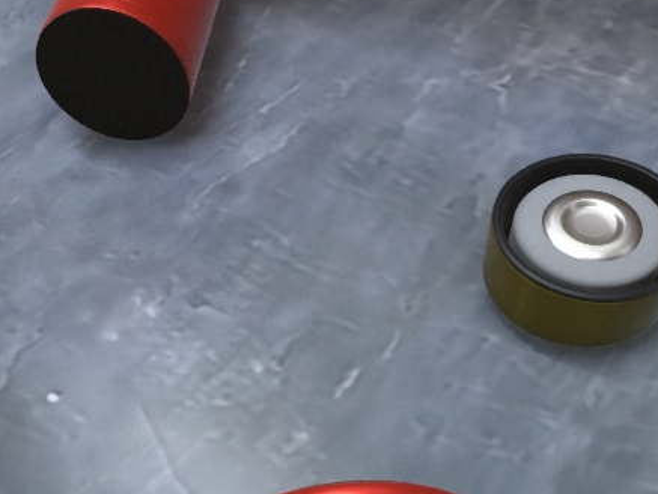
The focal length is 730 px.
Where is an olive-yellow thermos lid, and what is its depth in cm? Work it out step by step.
Pixel: (622, 225)
Opposite edges: (565, 346), (612, 156)
Apparent size = sqrt((612 - 565)**2 + (346 - 156)**2) = 196 px
Real size ~ 7.0 cm
Distance = focal length * real size / apparent size = 730 * 7.0 / 196 = 26.1 cm
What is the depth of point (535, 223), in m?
0.25
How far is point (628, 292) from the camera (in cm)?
22.5
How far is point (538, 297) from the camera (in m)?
0.24
